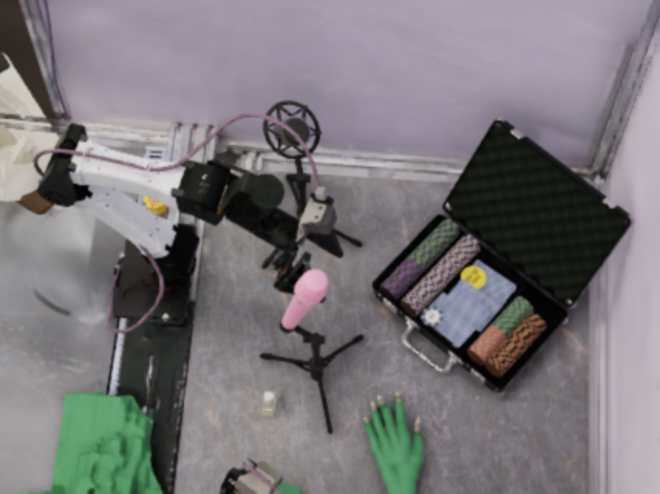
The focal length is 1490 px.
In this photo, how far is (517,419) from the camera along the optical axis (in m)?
2.59

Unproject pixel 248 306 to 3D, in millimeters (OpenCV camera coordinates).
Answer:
(-147, 107, 2680)

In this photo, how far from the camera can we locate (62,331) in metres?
2.66

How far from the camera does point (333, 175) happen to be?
9.166 ft

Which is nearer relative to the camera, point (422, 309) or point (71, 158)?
point (71, 158)

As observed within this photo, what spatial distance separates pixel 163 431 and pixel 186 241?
1.085ft

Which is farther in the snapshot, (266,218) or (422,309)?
(422,309)

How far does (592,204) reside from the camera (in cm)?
255.3

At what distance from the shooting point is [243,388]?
2615 mm

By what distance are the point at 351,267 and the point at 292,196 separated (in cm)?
18.1

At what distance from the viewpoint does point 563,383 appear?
2.62 meters

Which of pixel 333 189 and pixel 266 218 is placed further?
pixel 333 189

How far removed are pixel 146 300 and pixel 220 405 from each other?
0.24 metres

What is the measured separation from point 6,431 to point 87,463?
0.566ft

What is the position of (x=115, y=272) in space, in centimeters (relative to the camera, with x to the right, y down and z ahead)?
(-39.4, 4.7, 273.7)

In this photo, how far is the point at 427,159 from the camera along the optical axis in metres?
2.84

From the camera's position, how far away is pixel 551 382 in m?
2.62
